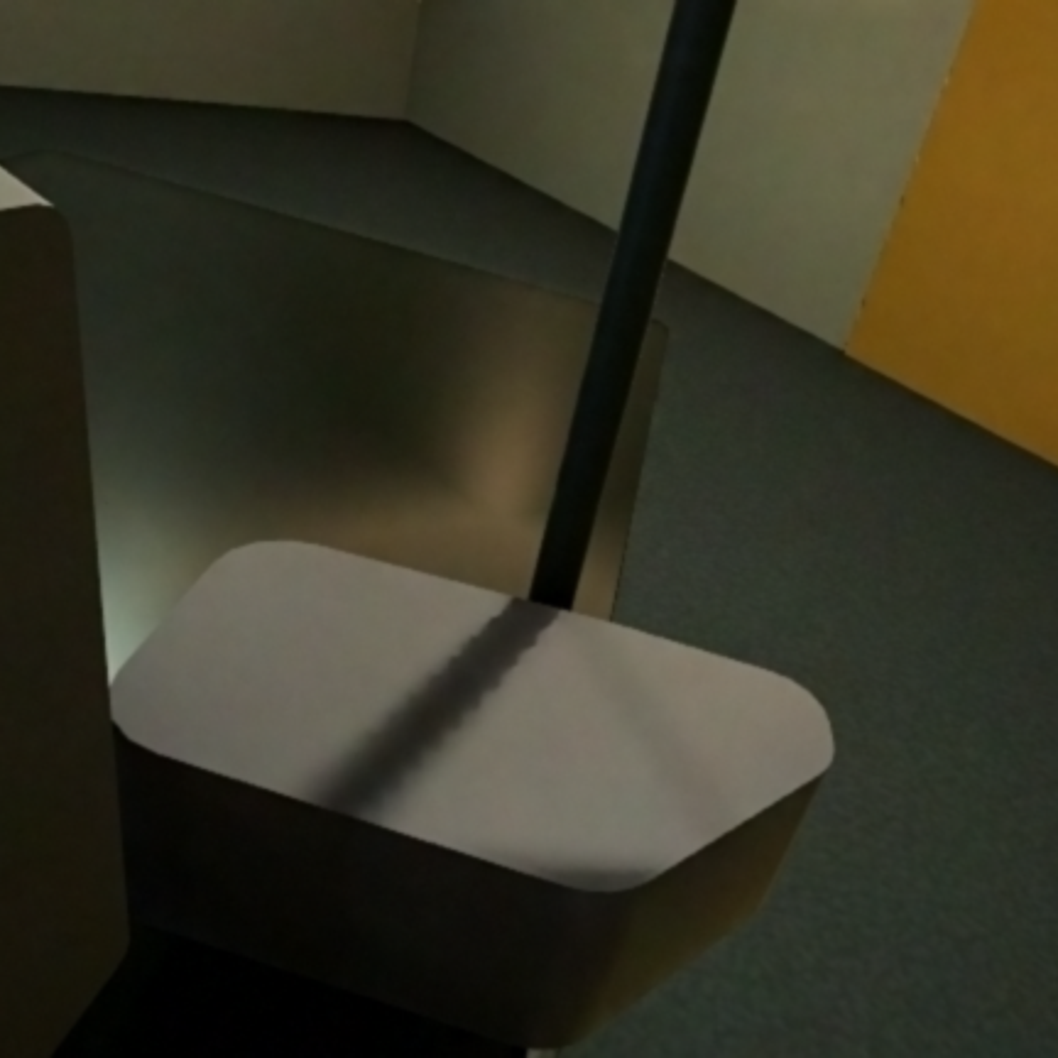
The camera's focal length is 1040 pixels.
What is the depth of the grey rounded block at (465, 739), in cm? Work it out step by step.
True span ≈ 12.7 cm
Opposite edges: (385, 1003), (510, 595)
Span in pixels = sqrt((510 - 385)^2 + (1003 - 595)^2) = 427 px
Depth = focal length * true span / span in pixels = 1040 * 12.7 / 427 = 30.9 cm
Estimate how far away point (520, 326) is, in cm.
87.2
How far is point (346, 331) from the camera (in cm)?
76.9
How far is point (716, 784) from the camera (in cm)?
29.7
